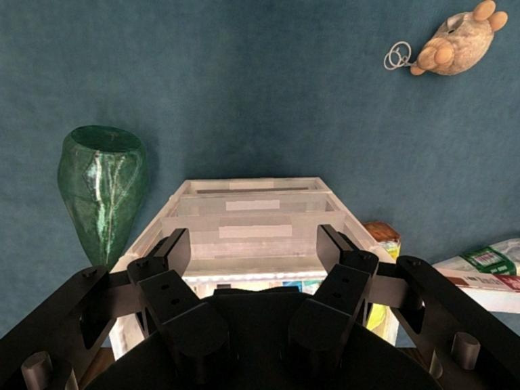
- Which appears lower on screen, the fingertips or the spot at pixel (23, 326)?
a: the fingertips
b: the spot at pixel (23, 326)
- b
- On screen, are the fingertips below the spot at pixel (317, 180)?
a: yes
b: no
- a
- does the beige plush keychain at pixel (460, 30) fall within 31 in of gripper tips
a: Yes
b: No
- a
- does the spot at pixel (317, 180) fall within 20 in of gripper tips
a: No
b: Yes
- b
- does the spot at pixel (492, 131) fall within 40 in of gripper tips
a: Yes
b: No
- a
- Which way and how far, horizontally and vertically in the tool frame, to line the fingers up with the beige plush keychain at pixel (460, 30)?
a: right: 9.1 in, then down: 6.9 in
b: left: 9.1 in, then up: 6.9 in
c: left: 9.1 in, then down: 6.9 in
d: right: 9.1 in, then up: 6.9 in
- d
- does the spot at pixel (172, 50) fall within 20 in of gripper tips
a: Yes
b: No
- a
